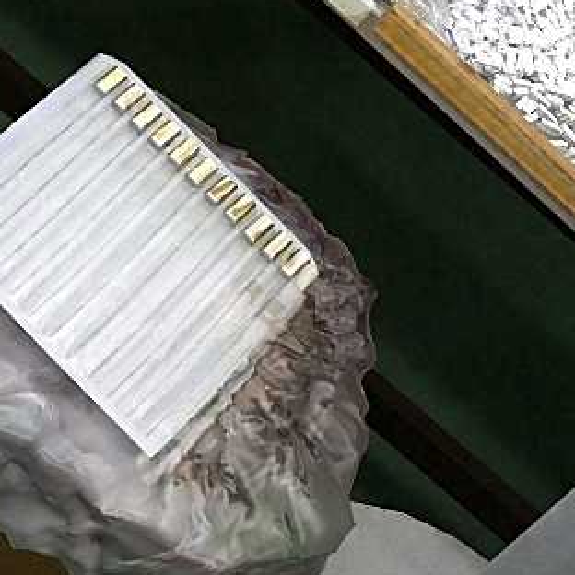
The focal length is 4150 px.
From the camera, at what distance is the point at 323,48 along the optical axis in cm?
506.9

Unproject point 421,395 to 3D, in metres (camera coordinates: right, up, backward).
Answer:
(0.154, -0.124, -4.788)

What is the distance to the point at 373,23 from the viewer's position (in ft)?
13.29

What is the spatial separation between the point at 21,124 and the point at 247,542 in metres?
0.45

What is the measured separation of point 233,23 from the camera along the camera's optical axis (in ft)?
16.38

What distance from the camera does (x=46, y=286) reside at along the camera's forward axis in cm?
379.0

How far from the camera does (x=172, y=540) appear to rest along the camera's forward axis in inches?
146.74

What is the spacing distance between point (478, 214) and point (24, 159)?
4.172 feet

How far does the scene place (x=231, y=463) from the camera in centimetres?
384.8

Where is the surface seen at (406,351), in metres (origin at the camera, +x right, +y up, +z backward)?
(0.138, -0.074, -4.819)

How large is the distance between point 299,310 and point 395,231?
0.93m

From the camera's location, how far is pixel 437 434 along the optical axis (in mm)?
4434

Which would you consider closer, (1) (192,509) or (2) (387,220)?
(1) (192,509)

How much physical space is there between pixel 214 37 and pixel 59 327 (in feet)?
4.07

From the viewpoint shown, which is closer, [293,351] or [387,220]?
[293,351]

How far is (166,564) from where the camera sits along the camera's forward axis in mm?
3749

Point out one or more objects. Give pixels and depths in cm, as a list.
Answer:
- white tray [54,251]: 382.6 cm
